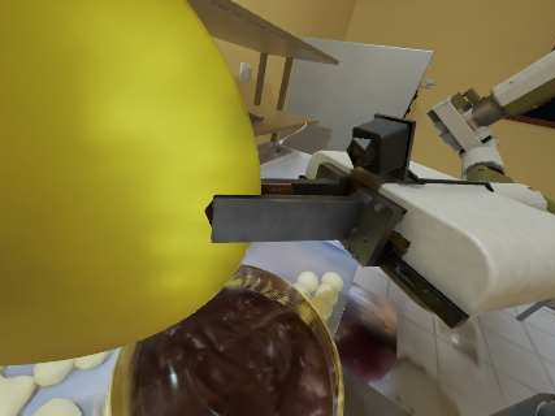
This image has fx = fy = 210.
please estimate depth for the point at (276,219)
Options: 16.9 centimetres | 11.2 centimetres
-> 11.2 centimetres
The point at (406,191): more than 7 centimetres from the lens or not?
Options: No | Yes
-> Yes
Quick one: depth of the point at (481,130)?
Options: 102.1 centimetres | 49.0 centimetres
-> 49.0 centimetres
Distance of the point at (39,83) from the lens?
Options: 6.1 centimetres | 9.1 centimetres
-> 6.1 centimetres
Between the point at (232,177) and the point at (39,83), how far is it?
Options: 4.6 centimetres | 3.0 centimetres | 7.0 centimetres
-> 7.0 centimetres
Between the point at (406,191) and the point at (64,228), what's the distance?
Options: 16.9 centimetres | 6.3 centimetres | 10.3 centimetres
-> 16.9 centimetres
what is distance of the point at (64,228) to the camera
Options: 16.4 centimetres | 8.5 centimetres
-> 8.5 centimetres
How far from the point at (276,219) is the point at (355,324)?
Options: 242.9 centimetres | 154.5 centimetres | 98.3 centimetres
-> 154.5 centimetres
